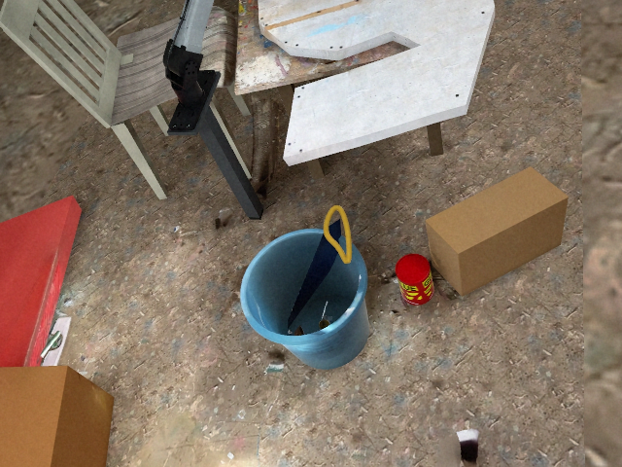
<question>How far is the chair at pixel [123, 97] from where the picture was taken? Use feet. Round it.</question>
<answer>6</answer>
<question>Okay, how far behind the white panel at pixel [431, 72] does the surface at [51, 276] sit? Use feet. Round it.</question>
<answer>2</answer>
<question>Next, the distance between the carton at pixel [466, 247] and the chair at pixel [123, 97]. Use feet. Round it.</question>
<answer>4</answer>
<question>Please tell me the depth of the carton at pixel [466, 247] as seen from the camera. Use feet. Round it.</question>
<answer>5</answer>
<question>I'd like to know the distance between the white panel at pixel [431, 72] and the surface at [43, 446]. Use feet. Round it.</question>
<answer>4</answer>
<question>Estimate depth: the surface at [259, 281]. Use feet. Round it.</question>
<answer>5</answer>
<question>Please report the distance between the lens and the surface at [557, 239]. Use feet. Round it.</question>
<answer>5</answer>
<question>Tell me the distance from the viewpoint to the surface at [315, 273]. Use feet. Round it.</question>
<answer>5</answer>
